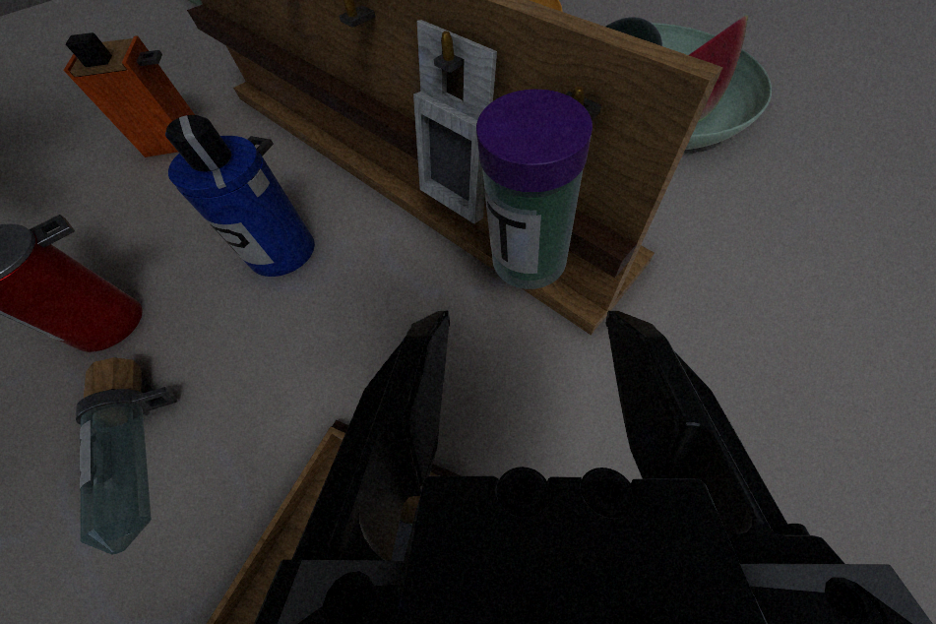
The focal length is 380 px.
* **pixel (933, 220) sideways correction:** right by 32.1 centimetres
* **fingertips → the purple-lidded green jar near (547, 149):** 5.4 centimetres
* **the tin near (60, 302) left/right from fingers:** left by 25.3 centimetres
